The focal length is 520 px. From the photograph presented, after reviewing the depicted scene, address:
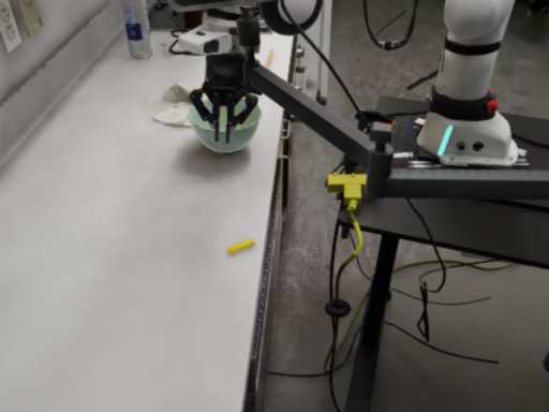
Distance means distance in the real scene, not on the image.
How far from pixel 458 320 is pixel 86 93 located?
148.8 centimetres

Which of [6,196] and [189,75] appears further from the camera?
[189,75]

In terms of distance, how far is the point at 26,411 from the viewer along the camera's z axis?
69.2 cm

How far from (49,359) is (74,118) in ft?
2.453

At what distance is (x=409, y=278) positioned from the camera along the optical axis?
6.822ft

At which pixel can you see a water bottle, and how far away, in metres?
[136, 41], 1.579 metres

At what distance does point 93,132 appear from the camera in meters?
1.270

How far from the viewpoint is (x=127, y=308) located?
32.79 inches

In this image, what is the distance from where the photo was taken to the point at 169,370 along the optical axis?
74.3cm

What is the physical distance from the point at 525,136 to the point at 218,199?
814mm

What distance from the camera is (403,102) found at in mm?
1496

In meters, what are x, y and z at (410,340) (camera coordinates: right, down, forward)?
(0.483, 0.479, 1.840)

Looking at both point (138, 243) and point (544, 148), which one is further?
point (544, 148)

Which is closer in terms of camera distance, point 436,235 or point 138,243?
point 138,243

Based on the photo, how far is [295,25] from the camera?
63.0 cm

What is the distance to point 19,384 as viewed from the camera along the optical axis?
2.375 feet

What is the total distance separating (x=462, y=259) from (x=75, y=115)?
1.612 m

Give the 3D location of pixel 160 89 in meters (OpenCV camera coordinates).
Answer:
(-0.322, -0.328, 1.459)
